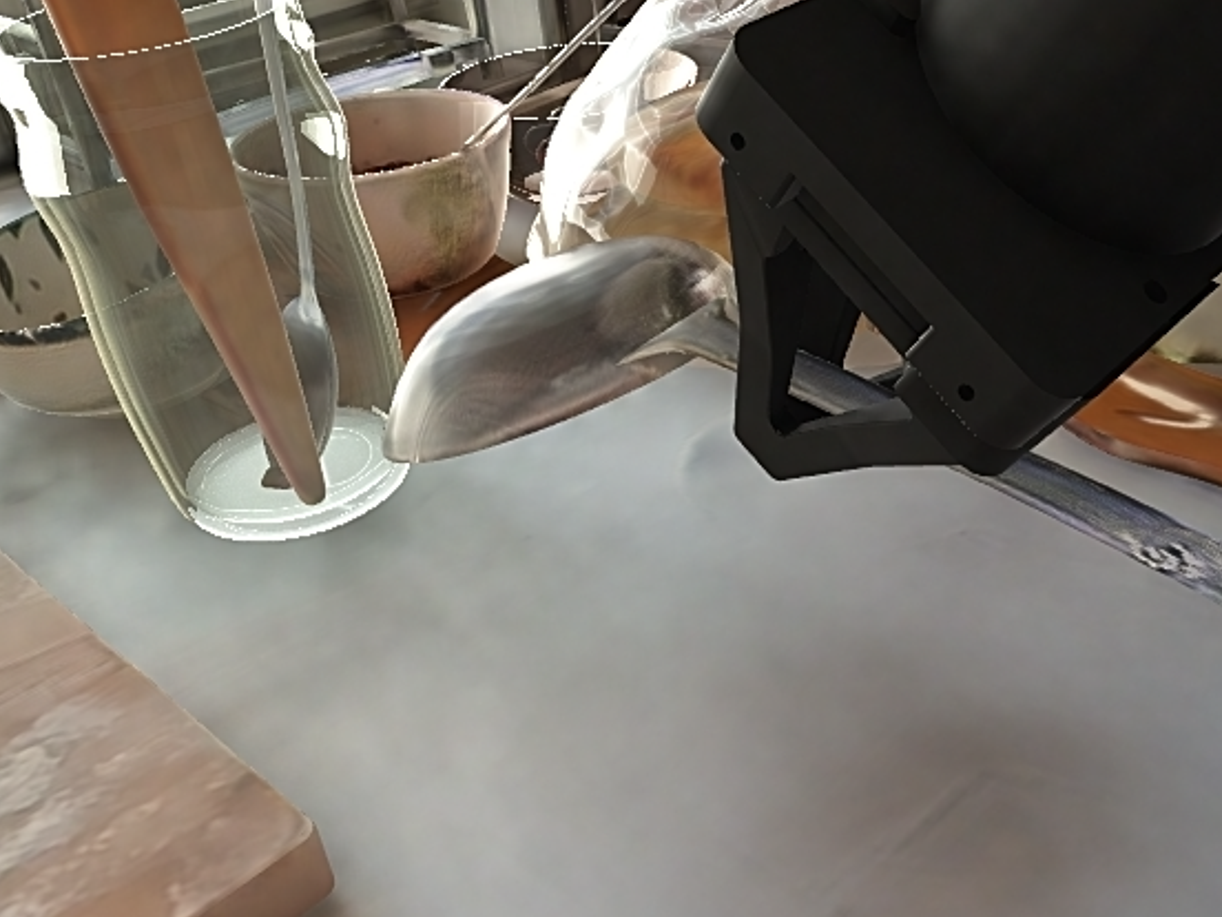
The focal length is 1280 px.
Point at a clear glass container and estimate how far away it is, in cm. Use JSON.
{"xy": [280, 280], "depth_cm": 34.5}
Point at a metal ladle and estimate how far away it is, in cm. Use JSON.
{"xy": [658, 289], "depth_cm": 28.5}
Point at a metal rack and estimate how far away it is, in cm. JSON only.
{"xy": [375, 76], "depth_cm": 61.2}
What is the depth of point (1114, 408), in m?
0.407
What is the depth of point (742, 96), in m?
0.166
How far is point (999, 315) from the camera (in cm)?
16.1
